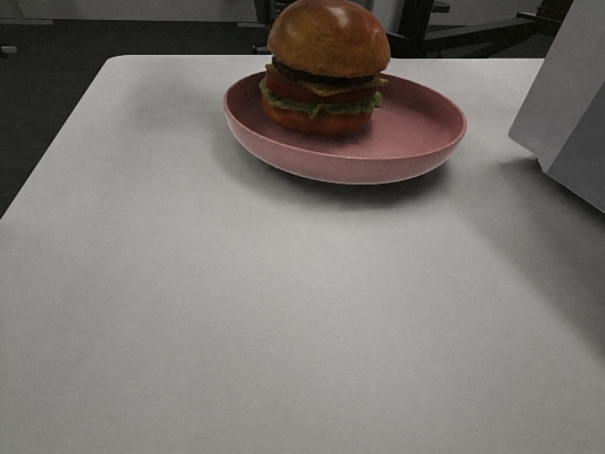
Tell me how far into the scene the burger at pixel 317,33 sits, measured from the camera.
244 millimeters
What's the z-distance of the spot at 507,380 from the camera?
141 millimeters
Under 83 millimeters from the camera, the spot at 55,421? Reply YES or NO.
NO
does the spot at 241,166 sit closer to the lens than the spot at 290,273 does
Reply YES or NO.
NO
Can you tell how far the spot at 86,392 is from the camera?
128 millimeters
